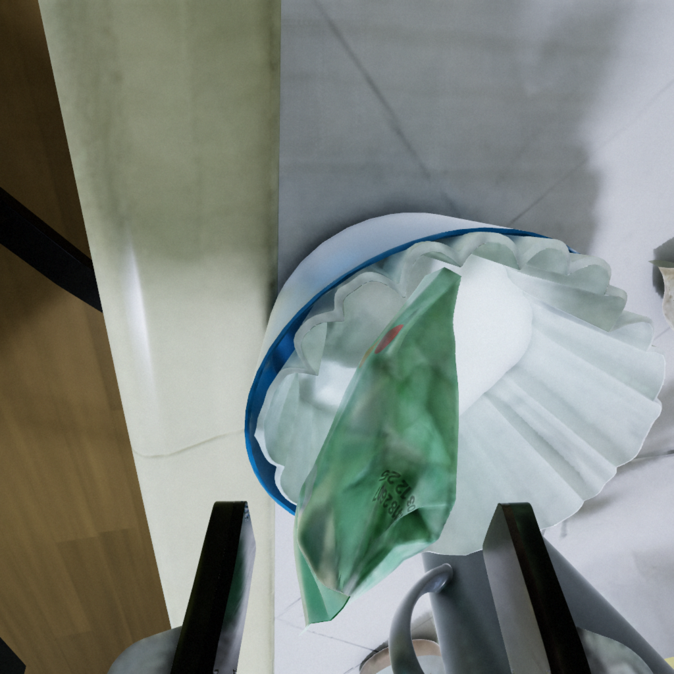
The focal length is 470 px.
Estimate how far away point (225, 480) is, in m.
0.20
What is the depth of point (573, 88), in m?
0.15
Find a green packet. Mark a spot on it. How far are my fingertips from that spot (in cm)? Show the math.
Where the fingertips would meet: pixel (366, 508), depth ≈ 11.3 cm
Green packet: pixel (409, 458), depth ≈ 10.0 cm
Ahead = object depth - fingertip depth = 10.0 - 11.3 = -1.3 cm
Right of the fingertips ≈ 0.8 cm
Down from the fingertips ≈ -1.6 cm
Distance = √(ahead² + right² + down²) = √((-1.3)² + 0.8² + (-1.6)²) = 2.2 cm
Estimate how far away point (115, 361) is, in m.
0.16
